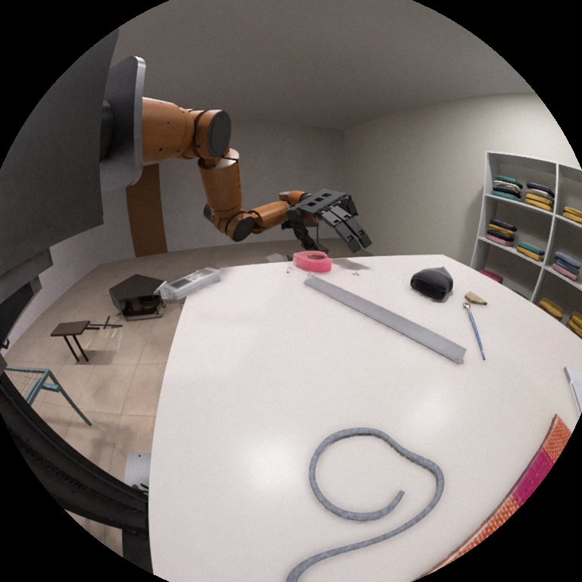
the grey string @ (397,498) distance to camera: 97 millimeters
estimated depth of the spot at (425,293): 397 millimeters
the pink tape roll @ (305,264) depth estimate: 507 millimeters
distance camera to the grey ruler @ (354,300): 364 millimeters
